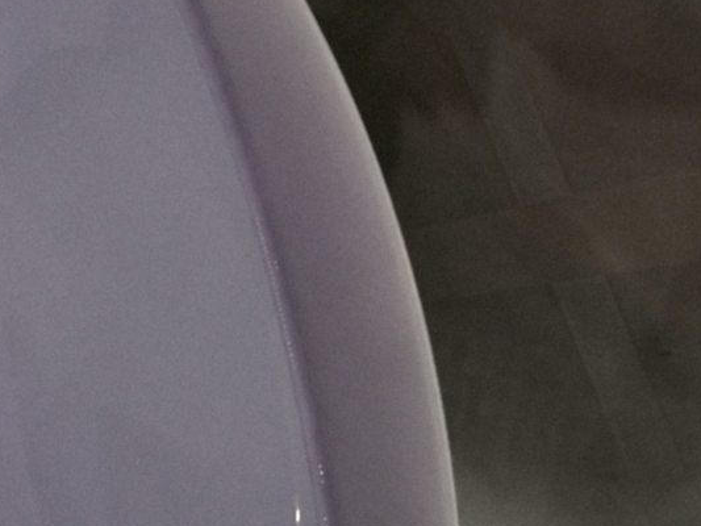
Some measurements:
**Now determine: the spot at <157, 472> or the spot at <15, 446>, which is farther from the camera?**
spot at <15, 446>

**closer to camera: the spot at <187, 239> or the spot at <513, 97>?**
spot at <187, 239>

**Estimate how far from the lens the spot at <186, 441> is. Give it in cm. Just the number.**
21.3

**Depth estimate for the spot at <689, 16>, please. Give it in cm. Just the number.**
21.4

